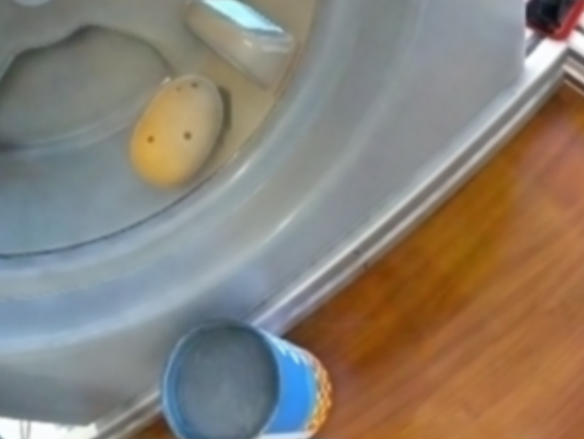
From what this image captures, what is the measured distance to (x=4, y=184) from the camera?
0.194 m

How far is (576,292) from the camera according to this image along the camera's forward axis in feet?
0.674

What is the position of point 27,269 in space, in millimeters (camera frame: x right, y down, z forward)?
(-121, 23, 165)

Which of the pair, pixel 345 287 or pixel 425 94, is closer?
pixel 425 94

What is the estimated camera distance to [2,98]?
0.191m

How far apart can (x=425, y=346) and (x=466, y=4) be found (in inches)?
6.99

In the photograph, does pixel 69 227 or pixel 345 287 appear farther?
pixel 345 287

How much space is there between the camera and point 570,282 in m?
0.209

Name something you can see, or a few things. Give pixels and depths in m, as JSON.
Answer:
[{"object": "potato", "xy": [192, 133], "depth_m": 0.186}, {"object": "can", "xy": [202, 376], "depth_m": 0.196}]

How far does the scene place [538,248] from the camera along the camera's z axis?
22.5cm

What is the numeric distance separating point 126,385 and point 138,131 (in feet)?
0.489

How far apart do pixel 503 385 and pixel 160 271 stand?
19.6 cm

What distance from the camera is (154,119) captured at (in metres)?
0.183

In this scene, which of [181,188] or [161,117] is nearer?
[161,117]

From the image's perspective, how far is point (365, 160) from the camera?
19.5 centimetres

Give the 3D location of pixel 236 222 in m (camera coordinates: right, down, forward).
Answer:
(-0.028, 0.001, 0.207)

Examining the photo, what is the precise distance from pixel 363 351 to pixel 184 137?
15.9 centimetres

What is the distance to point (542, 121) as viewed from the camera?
9.95 inches
